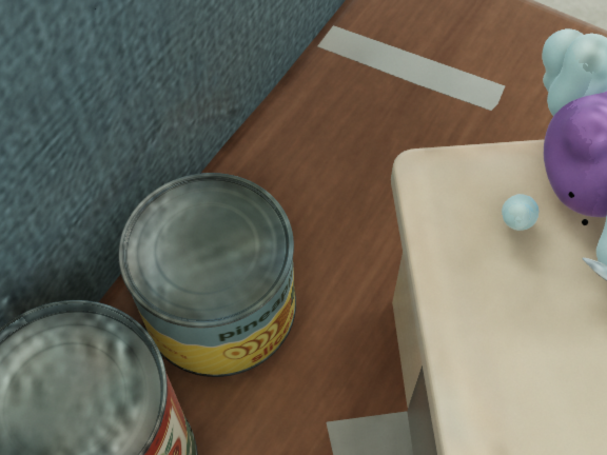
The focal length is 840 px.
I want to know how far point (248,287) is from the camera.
0.302 metres

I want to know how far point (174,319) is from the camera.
0.294 metres

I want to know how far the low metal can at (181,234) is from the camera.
0.313 metres

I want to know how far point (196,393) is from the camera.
0.335 metres

